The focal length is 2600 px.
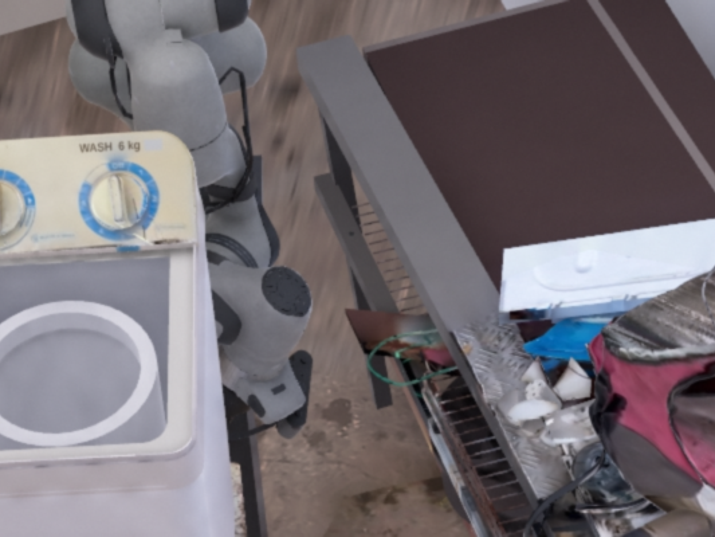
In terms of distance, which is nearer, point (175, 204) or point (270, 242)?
point (175, 204)

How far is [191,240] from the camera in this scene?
9.257 ft

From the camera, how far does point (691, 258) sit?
3613mm

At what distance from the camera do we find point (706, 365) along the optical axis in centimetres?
315.5

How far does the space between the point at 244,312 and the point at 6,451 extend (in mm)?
601

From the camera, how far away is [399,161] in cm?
385.9

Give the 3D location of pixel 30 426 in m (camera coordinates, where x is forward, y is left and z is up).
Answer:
(2.974, 0.375, -0.180)

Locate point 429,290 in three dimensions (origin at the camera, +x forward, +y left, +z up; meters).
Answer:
(3.667, -0.102, -0.031)

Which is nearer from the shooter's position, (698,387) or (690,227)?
(698,387)

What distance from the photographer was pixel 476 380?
11.614 feet

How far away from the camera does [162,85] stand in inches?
117.73

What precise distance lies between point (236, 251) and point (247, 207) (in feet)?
0.189

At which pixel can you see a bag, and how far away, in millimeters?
[666,430], 3232 millimeters

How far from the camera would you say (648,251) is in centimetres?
362.9

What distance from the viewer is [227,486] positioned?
10.313 feet

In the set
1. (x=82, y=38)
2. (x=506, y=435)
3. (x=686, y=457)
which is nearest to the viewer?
(x=82, y=38)

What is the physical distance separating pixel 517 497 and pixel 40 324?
1.427 metres

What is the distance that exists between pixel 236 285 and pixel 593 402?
49.4 cm
